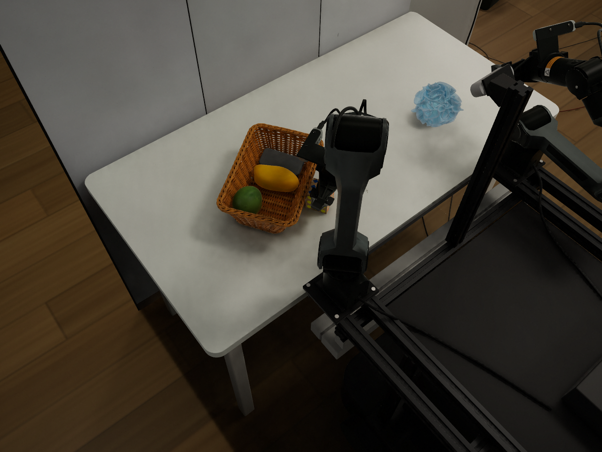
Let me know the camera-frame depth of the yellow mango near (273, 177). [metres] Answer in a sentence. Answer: Looking through the camera, the yellow mango near (273, 177) is about 1.30 meters away.
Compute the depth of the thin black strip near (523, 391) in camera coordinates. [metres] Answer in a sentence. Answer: From the lens, the thin black strip near (523, 391) is about 1.07 meters away.
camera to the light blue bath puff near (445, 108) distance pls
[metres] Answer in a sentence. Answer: From where the picture was taken, the light blue bath puff near (445, 108) is about 1.42 meters away.
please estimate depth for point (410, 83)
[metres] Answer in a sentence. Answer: Measured from the camera, point (410, 83) is 1.60 meters away.
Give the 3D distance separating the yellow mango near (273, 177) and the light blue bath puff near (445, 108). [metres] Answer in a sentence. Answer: The yellow mango near (273, 177) and the light blue bath puff near (445, 108) sit about 0.50 meters from each other.
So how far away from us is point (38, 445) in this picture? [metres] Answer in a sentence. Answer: Point (38, 445) is at a depth of 1.72 meters.
